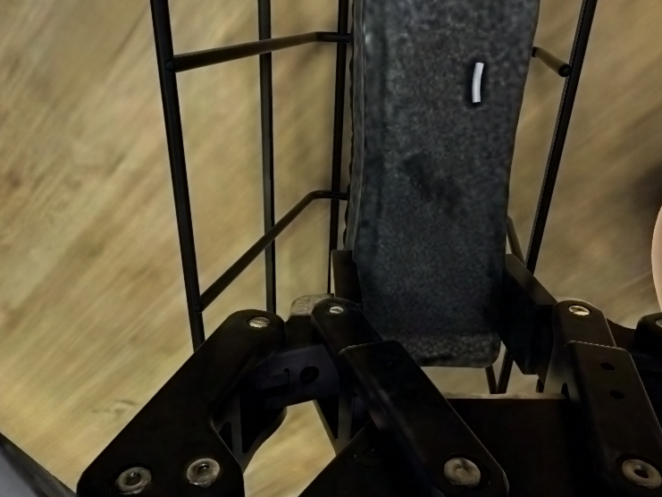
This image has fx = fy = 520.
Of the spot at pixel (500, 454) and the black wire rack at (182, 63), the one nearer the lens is the spot at pixel (500, 454).
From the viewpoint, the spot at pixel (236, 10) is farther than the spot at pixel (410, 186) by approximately 67 millimeters.
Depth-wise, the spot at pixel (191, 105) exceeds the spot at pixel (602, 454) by 164 millimeters.
